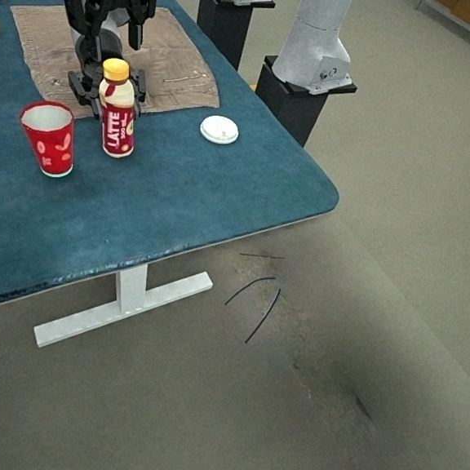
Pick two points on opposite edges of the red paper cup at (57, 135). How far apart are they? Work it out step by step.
Actual span ≈ 7.1 cm
Opposite edges: (31, 146), (72, 129)
Apparent span = √((72 − 31)² + (146 − 129)²) = 44 px
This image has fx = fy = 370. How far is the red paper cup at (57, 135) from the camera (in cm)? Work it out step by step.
Depth = focal length × actual span / apparent span = 370 × 7.1 / 44 = 59.7 cm
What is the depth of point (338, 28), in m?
0.87
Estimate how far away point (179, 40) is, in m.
0.99
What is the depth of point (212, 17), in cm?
123.9
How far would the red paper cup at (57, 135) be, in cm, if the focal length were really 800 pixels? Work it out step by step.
Depth = focal length × actual span / apparent span = 800 × 7.1 / 44 = 129.1 cm
